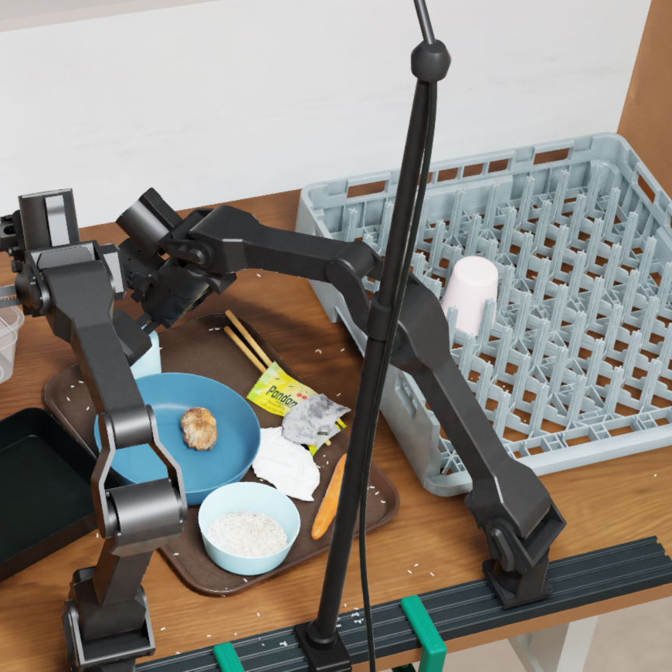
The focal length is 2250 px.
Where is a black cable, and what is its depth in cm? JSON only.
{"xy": [385, 366], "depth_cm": 220.2}
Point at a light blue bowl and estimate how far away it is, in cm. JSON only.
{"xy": [252, 494], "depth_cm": 267.5}
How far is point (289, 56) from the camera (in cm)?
298.6
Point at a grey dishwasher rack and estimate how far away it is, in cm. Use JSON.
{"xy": [600, 152], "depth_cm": 317.2}
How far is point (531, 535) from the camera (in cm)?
258.5
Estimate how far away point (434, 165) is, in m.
3.065
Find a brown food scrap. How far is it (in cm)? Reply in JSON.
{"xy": [203, 436], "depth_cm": 274.7}
